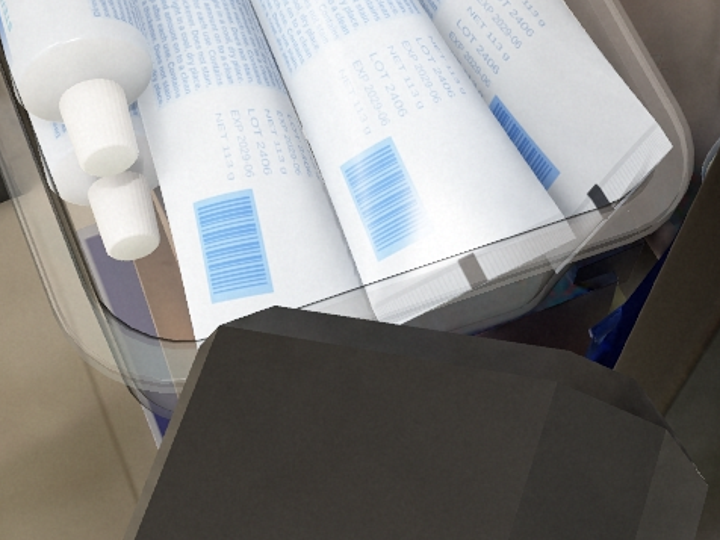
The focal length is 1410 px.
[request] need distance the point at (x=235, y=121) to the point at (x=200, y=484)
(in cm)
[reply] 23.3 centimetres.
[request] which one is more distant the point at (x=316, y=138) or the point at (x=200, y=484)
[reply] The point at (x=316, y=138).
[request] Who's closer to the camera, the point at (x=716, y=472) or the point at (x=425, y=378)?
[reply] The point at (x=425, y=378).
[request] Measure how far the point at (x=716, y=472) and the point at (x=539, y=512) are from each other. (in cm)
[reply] 19.6 centimetres.
